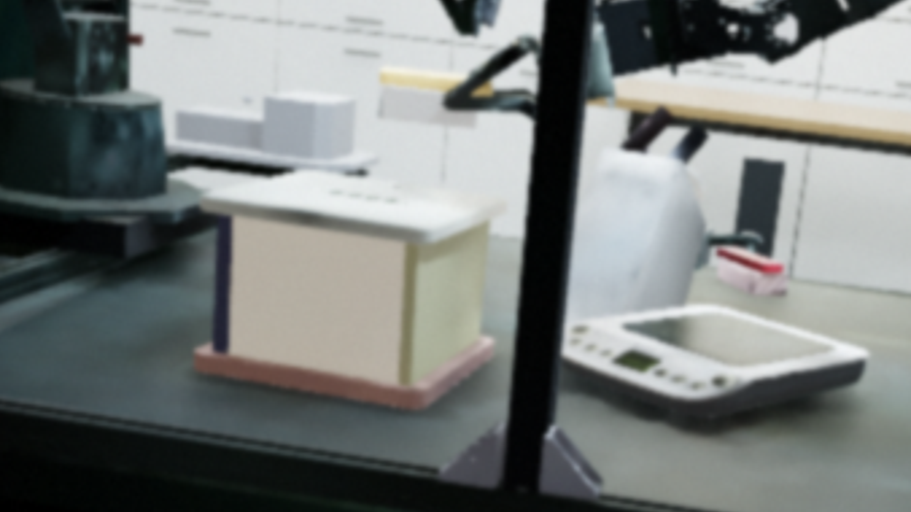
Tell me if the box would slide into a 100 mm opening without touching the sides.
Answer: No.
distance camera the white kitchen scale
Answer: 913 mm.
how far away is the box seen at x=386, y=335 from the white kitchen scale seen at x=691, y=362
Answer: 195 mm.
